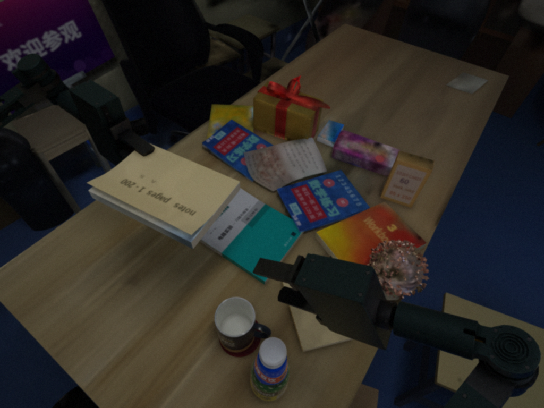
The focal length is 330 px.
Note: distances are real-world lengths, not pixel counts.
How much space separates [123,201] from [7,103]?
340 millimetres

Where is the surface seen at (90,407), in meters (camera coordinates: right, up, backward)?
(-0.558, -0.623, -1.018)

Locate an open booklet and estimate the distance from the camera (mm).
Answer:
(284, 169), 1003 mm

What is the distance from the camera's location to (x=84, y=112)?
596 millimetres

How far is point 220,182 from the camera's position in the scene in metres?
0.541

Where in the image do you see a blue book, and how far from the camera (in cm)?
(322, 207), 90.6 cm

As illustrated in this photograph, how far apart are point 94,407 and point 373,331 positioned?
1.024 meters

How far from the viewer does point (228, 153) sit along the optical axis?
104.2 cm

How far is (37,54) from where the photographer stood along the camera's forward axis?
2.053 feet

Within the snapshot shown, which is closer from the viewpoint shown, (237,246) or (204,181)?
(204,181)

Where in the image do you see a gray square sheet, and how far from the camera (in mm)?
(467, 80), 1406 mm

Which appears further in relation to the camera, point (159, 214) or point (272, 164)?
point (272, 164)

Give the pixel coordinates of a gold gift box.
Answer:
[274,118]

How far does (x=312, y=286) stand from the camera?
1.242 ft

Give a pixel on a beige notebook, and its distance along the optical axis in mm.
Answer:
[162,186], 530 mm

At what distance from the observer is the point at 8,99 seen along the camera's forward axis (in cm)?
62.5

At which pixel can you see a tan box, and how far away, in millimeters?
(418, 169), 845 millimeters

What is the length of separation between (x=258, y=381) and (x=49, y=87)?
673 millimetres

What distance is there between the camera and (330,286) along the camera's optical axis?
36.9cm

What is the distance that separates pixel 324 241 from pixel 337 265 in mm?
462

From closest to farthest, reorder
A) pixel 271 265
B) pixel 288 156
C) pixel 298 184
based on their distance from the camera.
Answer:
pixel 271 265
pixel 298 184
pixel 288 156

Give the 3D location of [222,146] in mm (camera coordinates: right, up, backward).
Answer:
(-157, 184, -1058)

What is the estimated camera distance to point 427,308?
373 mm
